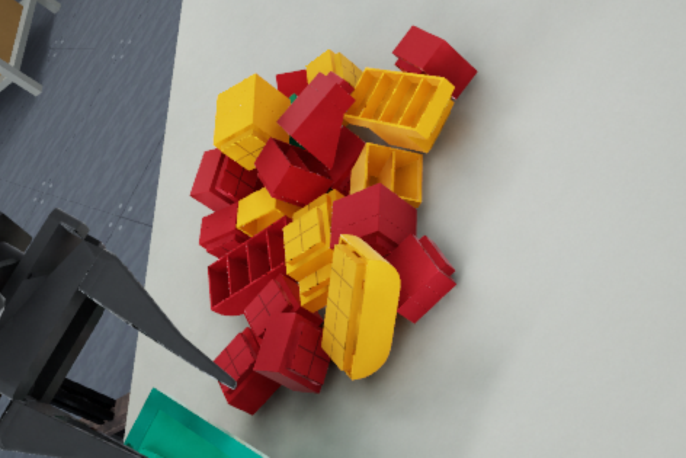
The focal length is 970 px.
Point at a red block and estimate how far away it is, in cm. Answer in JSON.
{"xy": [413, 253], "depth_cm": 47.9}
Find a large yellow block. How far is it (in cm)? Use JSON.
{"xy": [366, 339], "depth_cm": 46.7}
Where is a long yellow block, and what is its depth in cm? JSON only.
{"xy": [394, 101], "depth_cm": 52.4}
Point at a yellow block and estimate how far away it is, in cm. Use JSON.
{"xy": [244, 133], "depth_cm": 55.6}
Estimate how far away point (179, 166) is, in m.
0.71
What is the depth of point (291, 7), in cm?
70.8
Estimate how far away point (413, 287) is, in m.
0.47
